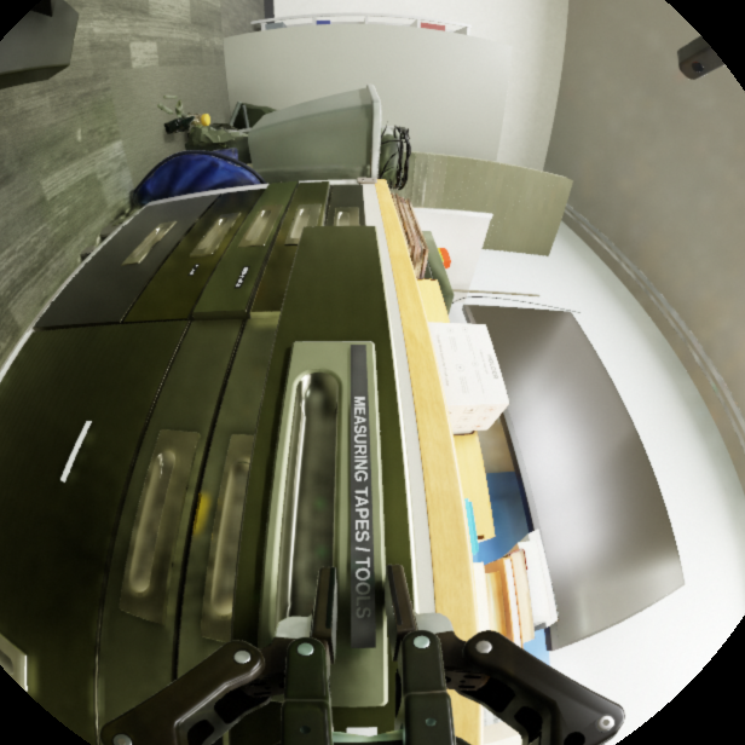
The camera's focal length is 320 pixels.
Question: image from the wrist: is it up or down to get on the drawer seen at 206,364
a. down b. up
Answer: b

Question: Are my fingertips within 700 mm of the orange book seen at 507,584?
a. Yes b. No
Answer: a

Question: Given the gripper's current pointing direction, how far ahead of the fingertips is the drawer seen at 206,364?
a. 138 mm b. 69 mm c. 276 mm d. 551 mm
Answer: c

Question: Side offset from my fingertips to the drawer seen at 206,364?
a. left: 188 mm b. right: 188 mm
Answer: a

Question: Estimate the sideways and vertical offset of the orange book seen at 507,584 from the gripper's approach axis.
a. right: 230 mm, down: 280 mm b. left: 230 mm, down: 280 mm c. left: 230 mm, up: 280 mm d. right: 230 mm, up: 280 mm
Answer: a

